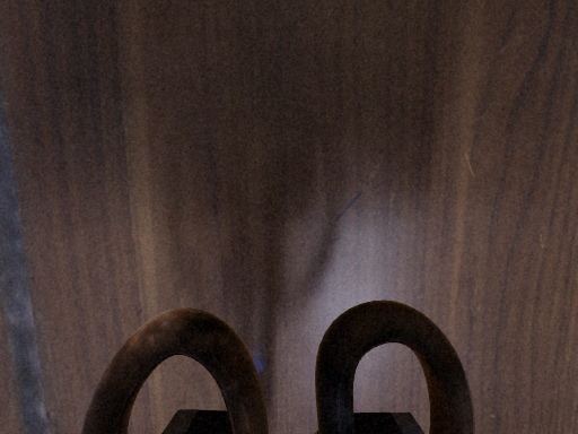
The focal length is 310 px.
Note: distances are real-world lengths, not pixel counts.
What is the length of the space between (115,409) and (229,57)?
158 mm

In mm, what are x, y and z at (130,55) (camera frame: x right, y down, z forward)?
(-83, -85, 163)

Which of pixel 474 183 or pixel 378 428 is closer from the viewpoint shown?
pixel 378 428

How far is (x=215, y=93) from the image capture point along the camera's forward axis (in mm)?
165

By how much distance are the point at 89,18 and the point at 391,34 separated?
156 millimetres

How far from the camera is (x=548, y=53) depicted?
0.159 metres

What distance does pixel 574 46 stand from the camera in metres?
0.158

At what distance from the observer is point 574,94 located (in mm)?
161

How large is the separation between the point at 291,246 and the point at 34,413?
193 millimetres

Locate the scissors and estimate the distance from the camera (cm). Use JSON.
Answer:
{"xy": [131, 364], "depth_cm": 5.9}

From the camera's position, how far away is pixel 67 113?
16.8 cm

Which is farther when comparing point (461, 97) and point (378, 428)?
point (461, 97)

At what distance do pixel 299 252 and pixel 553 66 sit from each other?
163 millimetres

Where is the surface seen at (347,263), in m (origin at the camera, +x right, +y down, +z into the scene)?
(0.033, 0.027, 0.176)

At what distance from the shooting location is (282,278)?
0.178 metres

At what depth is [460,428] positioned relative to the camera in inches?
2.84

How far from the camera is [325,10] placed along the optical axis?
158mm

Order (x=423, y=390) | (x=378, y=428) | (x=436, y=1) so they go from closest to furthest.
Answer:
(x=378, y=428) < (x=436, y=1) < (x=423, y=390)
